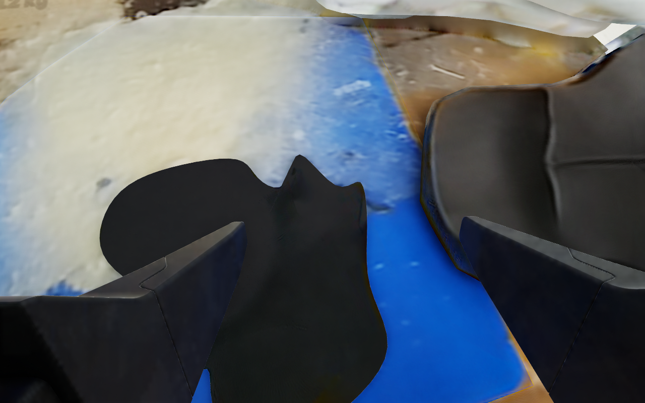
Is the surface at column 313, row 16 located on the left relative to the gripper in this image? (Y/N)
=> Y
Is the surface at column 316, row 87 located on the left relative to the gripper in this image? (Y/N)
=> Y
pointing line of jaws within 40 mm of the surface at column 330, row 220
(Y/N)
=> Y
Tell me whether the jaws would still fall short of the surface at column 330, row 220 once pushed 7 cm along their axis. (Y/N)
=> N
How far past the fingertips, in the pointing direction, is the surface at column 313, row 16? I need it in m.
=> 0.167 m
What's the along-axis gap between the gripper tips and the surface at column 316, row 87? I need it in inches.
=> 4.8 in
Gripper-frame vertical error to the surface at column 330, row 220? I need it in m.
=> down by 0.023 m
